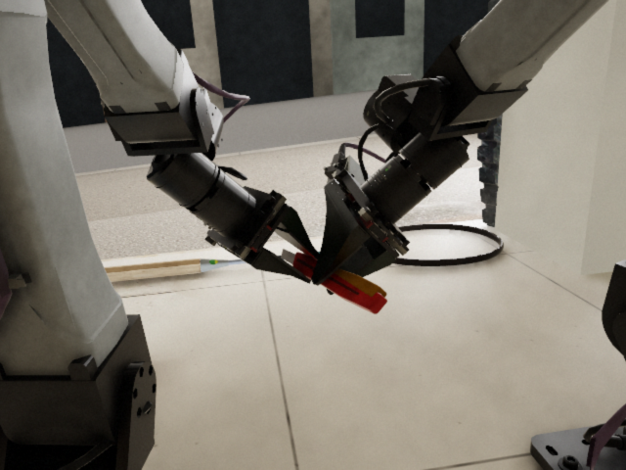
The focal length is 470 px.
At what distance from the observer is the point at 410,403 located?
439 millimetres

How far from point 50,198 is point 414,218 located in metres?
1.761

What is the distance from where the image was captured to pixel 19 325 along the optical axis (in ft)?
0.776

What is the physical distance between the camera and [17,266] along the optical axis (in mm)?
223

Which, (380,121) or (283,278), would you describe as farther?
(283,278)

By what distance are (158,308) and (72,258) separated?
42.7cm

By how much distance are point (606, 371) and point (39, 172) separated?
1.694ft

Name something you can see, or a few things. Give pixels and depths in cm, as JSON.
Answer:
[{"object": "red yellow utility knife", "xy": [364, 294], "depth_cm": 45.9}]

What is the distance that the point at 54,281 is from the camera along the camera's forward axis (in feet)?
0.758

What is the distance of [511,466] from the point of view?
0.366 meters

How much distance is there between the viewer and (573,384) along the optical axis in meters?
0.457

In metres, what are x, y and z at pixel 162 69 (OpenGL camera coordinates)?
(-0.118, 0.130, -0.364)

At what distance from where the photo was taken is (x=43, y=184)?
22.3 centimetres

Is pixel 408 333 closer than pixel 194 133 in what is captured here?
No

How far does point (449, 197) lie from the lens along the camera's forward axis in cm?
212.9

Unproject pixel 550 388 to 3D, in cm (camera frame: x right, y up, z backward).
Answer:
(22.3, -14.4, -45.3)

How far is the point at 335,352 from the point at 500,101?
30.6 cm

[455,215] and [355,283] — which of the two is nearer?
[355,283]
